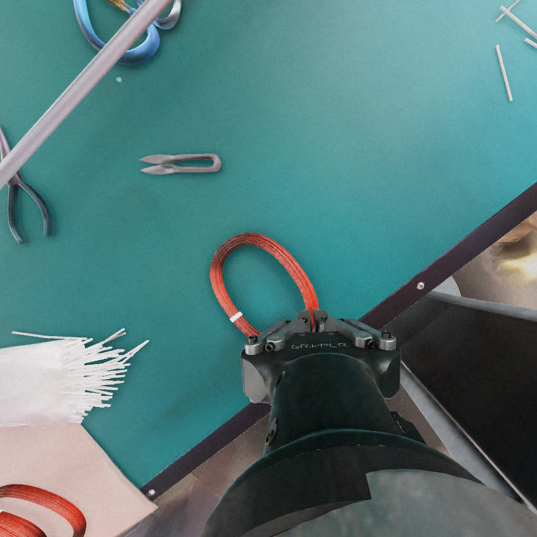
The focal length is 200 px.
Q1. What's the distance between the gripper's fingertips and the scissors at [132, 54]? (in inches) Roughly is fine.
A1. 13 inches

